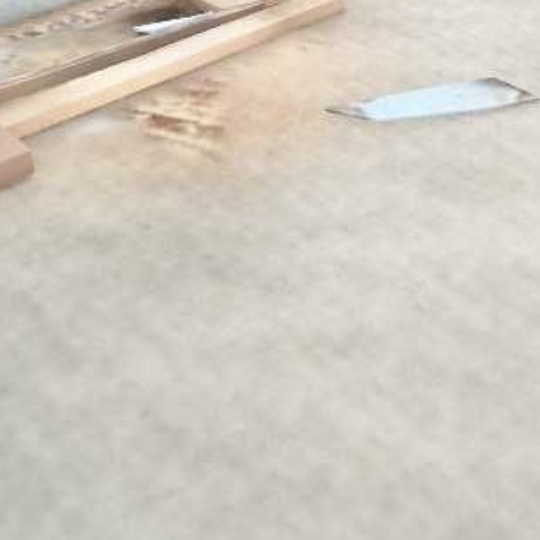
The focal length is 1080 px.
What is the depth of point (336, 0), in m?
0.81
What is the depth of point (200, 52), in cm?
72.4
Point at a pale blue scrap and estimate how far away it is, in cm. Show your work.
Pixel: (454, 105)
Opposite edges: (346, 116), (520, 88)
Size in pixels = √((520 - 346)² + (116 - 88)²) = 176 px
Actual size ≈ 11.8 cm
Depth = focal length × actual size / size in pixels = 1080 × 11.8 / 176 = 72.4 cm
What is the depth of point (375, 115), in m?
0.67
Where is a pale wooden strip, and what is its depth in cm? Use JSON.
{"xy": [85, 97], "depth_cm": 66.6}
